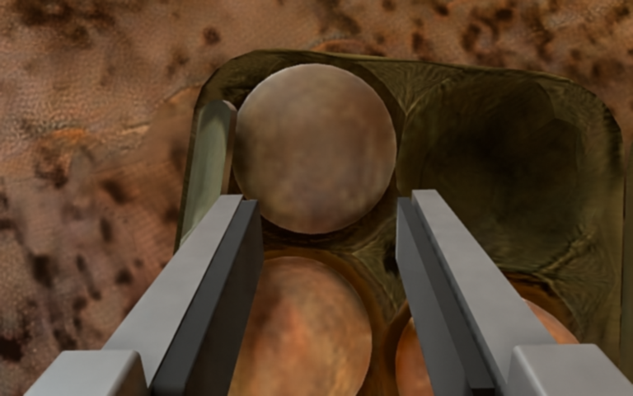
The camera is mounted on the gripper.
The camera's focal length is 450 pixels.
Do you need to move left to be aligned with the point at (11, 51)? Format: JSON
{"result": true}
Should the gripper go up or down in the onboard camera view so it's aimed squarely at the point at (528, 285)? Format: JSON
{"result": "down"}
Hey, is the hand aimed at the pale egg located at (294, 171) to within about 2 centimeters? Format: JSON
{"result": true}
If the hand keeps moving straight where it points, how far until the fingertips are level with the point at (11, 51) (cm)? Round it. Format: JSON
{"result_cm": 9}
